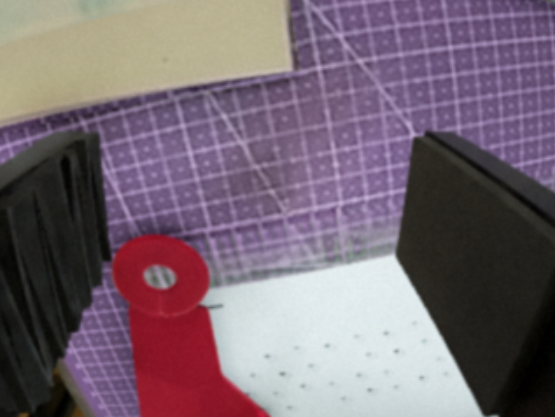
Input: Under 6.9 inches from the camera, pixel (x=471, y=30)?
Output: yep
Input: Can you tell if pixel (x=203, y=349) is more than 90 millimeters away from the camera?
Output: yep
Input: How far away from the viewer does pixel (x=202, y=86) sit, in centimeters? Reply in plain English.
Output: From where the picture was taken, pixel (x=202, y=86) is about 13.9 centimeters away.
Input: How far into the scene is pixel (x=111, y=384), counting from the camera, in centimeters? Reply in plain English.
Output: The distance from the camera to pixel (x=111, y=384) is 18.8 centimeters.
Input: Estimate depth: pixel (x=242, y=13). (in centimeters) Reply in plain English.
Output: In camera coordinates, pixel (x=242, y=13) has a depth of 12.7 centimeters.
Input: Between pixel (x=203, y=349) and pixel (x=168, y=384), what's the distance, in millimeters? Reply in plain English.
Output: Measured in 3D, the distance from pixel (x=203, y=349) to pixel (x=168, y=384) is 29 millimeters.
